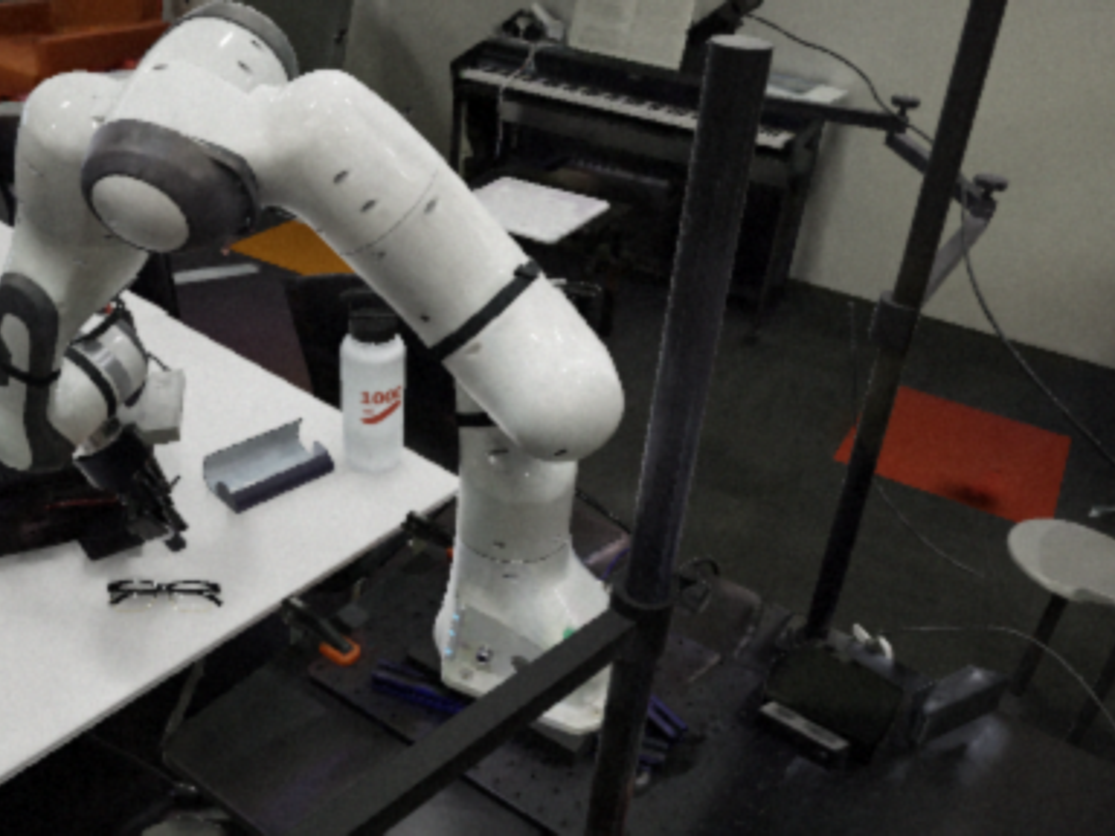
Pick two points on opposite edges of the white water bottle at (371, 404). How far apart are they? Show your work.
Actual size: about 8.7 cm
Edge pixels: (343, 404), (403, 404)
Size in pixels = 403 - 343 = 60 px
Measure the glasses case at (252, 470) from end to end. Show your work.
Actual size: about 17.7 cm
Edge pixels: (209, 490), (319, 441)
Size in pixels = sqrt((319 - 209)^2 + (490 - 441)^2) = 120 px
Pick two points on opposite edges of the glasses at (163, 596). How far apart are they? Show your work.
Actual size: about 12.1 cm
Edge pixels: (110, 596), (214, 596)
Size in pixels = 214 - 110 = 104 px
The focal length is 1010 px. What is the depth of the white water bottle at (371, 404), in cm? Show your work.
Depth = focal length * actual size / size in pixels = 1010 * 8.7 / 60 = 146.4 cm
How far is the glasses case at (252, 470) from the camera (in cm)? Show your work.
Depth = focal length * actual size / size in pixels = 1010 * 17.7 / 120 = 149.0 cm
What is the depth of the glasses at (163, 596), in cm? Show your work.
Depth = focal length * actual size / size in pixels = 1010 * 12.1 / 104 = 117.5 cm
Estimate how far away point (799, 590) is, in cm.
250.7
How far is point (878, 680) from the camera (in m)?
1.084
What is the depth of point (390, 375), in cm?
144.3
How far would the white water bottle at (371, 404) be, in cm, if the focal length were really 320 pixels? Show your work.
Depth = focal length * actual size / size in pixels = 320 * 8.7 / 60 = 46.4 cm
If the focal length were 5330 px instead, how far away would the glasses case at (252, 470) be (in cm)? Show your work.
Depth = focal length * actual size / size in pixels = 5330 * 17.7 / 120 = 786.2 cm
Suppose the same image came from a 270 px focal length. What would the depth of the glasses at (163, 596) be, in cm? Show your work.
Depth = focal length * actual size / size in pixels = 270 * 12.1 / 104 = 31.4 cm
